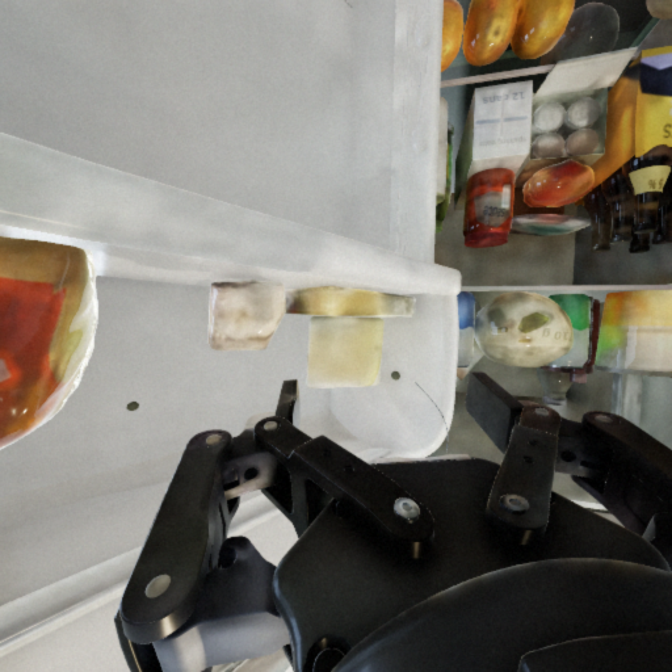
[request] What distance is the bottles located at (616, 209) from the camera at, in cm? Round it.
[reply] It's about 52 centimeters away.
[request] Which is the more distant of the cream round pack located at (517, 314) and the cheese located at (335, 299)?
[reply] Looks like the cream round pack.
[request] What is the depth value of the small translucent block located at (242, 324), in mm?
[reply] 177 millimeters, roughly.
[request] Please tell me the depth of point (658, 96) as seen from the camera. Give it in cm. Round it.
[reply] Around 43 centimeters.
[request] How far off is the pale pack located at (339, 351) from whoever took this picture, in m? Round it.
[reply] The depth is 0.19 meters.
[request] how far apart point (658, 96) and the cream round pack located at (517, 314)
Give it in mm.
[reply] Roughly 334 millimeters.
